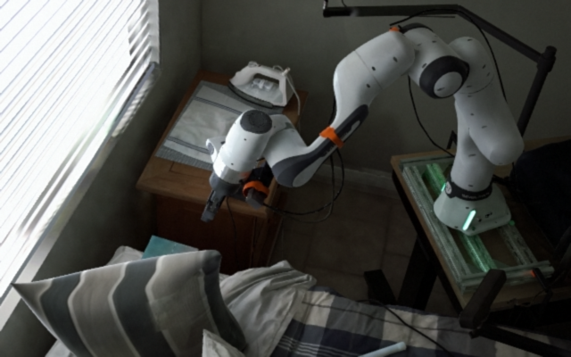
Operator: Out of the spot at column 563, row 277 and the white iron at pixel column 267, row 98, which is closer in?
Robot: The spot at column 563, row 277.
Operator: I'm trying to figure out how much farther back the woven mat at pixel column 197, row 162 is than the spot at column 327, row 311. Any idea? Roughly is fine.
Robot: 0.4m.
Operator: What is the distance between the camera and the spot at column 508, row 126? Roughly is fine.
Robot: 1.9m.
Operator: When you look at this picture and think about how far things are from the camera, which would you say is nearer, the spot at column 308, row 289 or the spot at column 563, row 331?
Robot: The spot at column 308, row 289.
